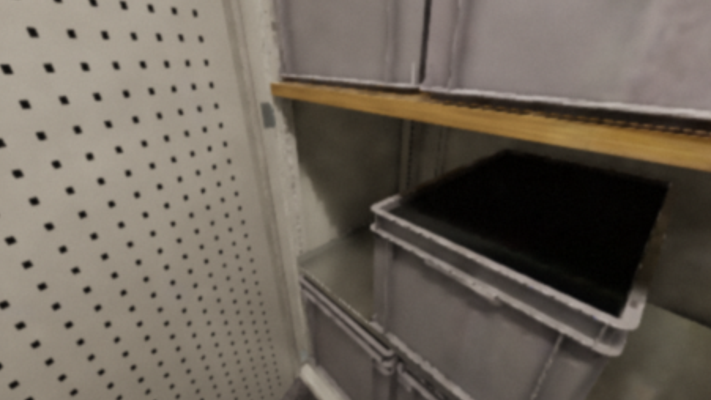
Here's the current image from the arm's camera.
### Let me know whether point (123, 296) is farther from the camera than 0.3 metres.
yes

### the crate at pixel (486, 284) further than 0.17 metres from cam
yes

### distance camera point (160, 311)
A rough figure will do. Tell me briefly.
About 0.57 metres from the camera.

### How far is point (382, 46) from where the picture was taken? A rough figure will do. Answer in a sentence.
I'd estimate 0.47 metres.

### Does point (235, 318) lie farther from the camera than point (92, 170)?
yes

### Give me the range from the camera to point (194, 237). A rough figure will do. Answer in a sentence.
That's 0.61 metres.

